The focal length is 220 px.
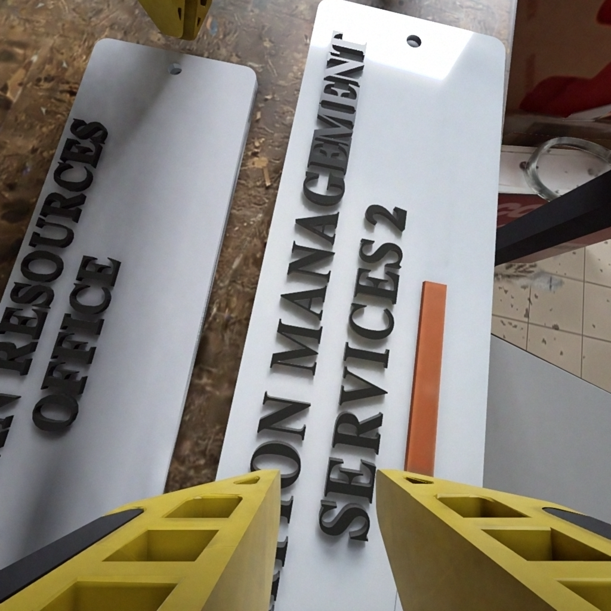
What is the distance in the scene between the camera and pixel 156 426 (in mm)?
140

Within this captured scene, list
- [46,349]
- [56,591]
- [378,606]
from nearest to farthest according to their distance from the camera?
[56,591]
[378,606]
[46,349]

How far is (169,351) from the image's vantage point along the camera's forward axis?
14.6cm

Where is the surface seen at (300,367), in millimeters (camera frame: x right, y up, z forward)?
(-3, -31, 110)

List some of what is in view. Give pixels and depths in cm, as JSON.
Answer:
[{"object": "ring", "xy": [576, 142], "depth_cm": 66.6}]

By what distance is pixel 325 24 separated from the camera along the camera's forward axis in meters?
0.143

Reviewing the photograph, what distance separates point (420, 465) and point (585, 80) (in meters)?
1.194

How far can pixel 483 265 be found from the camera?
0.414ft

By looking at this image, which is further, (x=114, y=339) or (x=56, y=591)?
(x=114, y=339)

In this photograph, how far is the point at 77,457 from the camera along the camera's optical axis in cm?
13.5

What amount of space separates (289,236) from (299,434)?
0.101m

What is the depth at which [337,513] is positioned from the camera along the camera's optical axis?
4.11 inches

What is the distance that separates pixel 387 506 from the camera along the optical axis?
5.6 cm

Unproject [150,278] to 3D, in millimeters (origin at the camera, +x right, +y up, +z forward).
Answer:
(-107, 18, 152)

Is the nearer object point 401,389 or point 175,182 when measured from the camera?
point 401,389

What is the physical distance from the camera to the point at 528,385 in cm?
41.1

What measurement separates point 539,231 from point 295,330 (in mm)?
388

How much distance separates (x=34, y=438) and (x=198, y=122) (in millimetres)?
240
